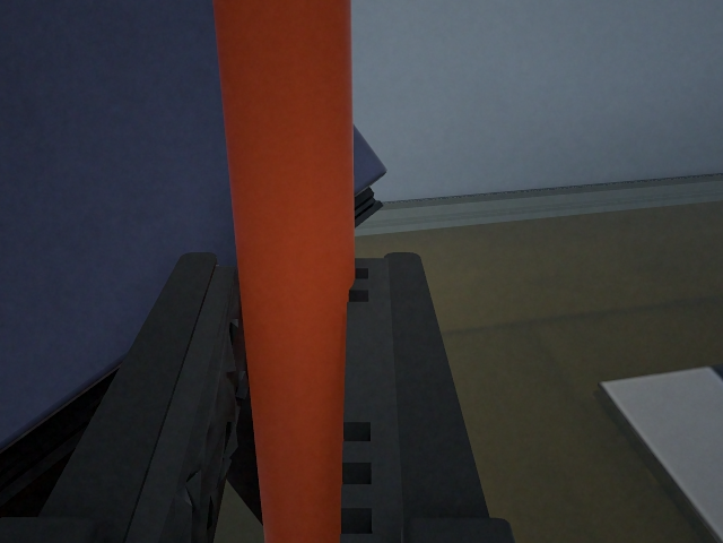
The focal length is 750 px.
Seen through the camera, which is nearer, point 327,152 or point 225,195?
point 327,152

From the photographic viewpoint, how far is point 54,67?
107 mm

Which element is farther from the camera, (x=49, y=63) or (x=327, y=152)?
(x=49, y=63)

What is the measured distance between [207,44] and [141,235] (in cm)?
4.3

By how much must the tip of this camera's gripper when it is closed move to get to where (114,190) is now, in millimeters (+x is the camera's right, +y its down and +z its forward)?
(-28, -17, 25)

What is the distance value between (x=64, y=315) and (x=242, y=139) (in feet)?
0.147

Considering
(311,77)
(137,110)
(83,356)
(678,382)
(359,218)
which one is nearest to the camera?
(311,77)

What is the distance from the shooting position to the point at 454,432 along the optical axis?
54mm

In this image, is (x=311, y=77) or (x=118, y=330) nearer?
(x=311, y=77)

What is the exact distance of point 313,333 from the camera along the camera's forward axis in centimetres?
6.9

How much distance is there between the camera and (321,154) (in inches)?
2.39

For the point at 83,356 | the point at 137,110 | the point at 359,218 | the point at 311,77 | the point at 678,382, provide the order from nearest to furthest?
the point at 311,77 < the point at 83,356 < the point at 137,110 < the point at 359,218 < the point at 678,382

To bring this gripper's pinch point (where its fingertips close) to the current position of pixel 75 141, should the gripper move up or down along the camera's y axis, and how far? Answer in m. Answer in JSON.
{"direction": "up", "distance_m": 0.023}

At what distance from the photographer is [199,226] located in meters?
0.111

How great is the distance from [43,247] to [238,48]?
0.051m

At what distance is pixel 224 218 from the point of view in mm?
115

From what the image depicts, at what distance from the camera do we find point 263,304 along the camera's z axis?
0.068 metres

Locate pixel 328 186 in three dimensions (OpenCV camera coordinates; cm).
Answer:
(-0.3, -0.7, 6.2)

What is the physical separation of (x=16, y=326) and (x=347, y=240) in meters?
0.045

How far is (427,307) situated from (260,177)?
19 millimetres

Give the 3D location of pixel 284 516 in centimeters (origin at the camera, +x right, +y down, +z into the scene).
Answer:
(-0.9, 2.7, 8.3)

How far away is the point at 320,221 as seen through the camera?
0.064 metres

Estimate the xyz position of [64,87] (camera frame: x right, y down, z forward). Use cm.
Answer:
(-4.2, -2.6, 10.7)

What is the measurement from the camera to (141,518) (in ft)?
0.158

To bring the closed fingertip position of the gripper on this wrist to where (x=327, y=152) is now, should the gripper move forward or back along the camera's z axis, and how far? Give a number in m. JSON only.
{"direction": "back", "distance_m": 0.019}

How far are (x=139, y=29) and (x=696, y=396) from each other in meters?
0.256

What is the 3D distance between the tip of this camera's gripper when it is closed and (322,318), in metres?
0.012
